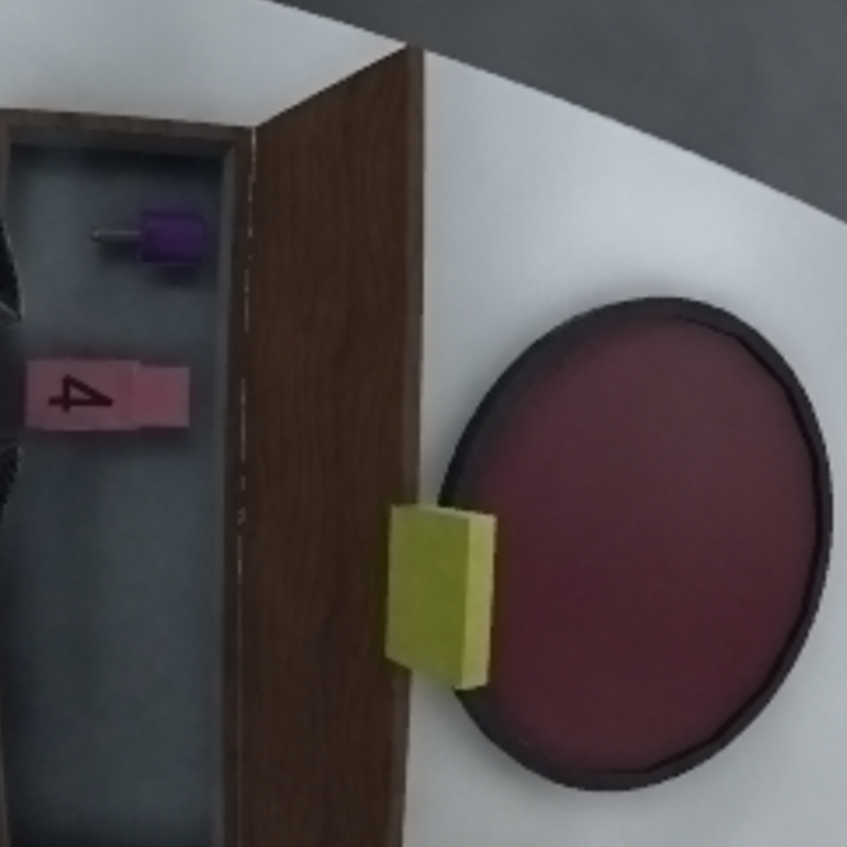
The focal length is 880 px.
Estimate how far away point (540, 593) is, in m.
0.296
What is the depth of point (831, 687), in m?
0.353
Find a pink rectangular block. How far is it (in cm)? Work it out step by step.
Pixel: (75, 407)
Edge pixels: (24, 393), (189, 393)
Size in the image = 189 − 24 = 165 px
True size ≈ 4.7 cm
Distance from the camera = focal length × true size / size in the image = 880 × 4.7 / 165 = 25.1 cm
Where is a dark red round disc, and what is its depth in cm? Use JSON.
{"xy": [666, 610], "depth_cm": 31.3}
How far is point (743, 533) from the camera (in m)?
0.326
